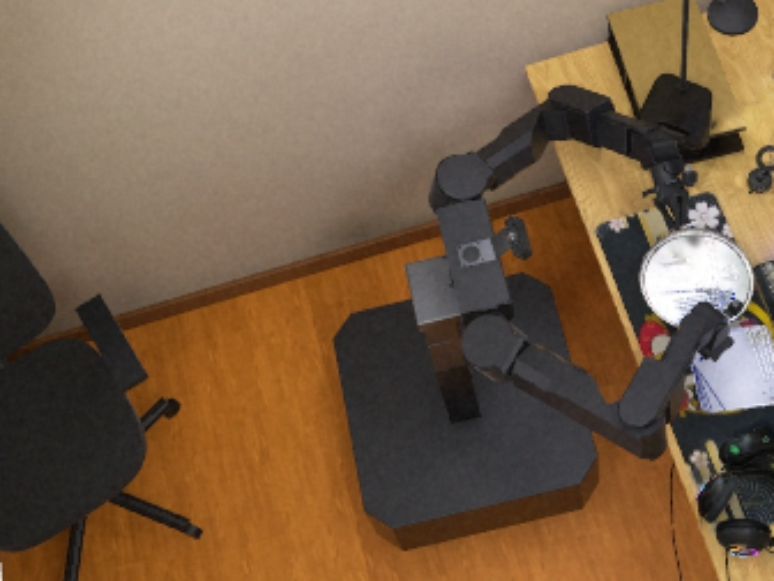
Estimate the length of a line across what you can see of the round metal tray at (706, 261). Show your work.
True size ≈ 25.3 cm
Edges: (640, 278), (753, 273)
Apparent size = √((753 − 640)² + (278 − 273)²) = 113 px
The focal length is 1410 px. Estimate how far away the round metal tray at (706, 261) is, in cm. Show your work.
Depth = focal length × true size ÷ apparent size = 1410 × 25.3 ÷ 113 = 315.7 cm
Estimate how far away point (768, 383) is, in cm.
307.3
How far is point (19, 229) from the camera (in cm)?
366.2
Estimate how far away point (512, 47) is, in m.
3.550
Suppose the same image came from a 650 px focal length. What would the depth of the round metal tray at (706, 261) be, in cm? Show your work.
Depth = focal length × true size ÷ apparent size = 650 × 25.3 ÷ 113 = 145.5 cm
